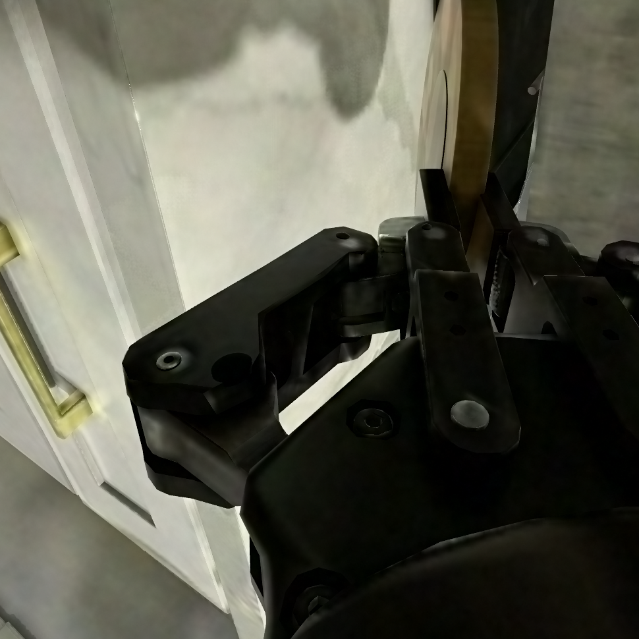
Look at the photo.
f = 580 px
**Question:** How much is the distance from the brown wooden disc located at x=469, y=73 to the surface at x=321, y=505?
1) 5.5 centimetres
2) 11.2 centimetres
**Answer:** 2) 11.2 centimetres

**Question:** The brown wooden disc located at x=469, y=73 is how far from the camera?
1) 13.7 centimetres
2) 5.7 centimetres
3) 21.2 centimetres
4) 8.9 centimetres
**Answer:** 1) 13.7 centimetres

**Question:** Depth of the surface at x=520, y=394 from the viewer?
1) 8.8 centimetres
2) 18.3 centimetres
**Answer:** 1) 8.8 centimetres

**Question:** Along the viewing direction, how far away is the surface at x=321, y=505?
1) 2.7 centimetres
2) 7.3 centimetres
3) 12.0 centimetres
4) 4.4 centimetres
**Answer:** 2) 7.3 centimetres

**Question:** Would the surface at x=240, y=475 be farther from the viewpoint than the surface at x=450, y=551?
1) No
2) Yes
**Answer:** 2) Yes

**Question:** Please verify whether the lens is less than 20 centimetres from the surface at x=636, y=280.
1) No
2) Yes
**Answer:** 2) Yes

